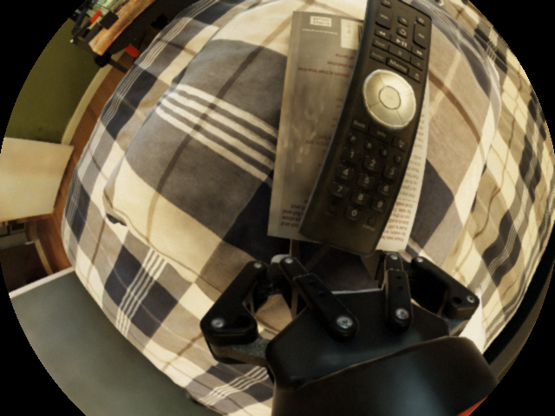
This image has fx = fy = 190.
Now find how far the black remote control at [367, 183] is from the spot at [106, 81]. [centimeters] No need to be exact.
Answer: Approx. 198 cm
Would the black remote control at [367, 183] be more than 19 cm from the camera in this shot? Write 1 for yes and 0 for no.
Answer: 0
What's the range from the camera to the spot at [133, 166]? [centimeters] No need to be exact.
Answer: Approx. 15 cm
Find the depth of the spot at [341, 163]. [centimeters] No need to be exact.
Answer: Approx. 10 cm
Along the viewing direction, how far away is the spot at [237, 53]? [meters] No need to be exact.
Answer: Approx. 0.13 m
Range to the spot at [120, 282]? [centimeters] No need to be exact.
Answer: Approx. 30 cm
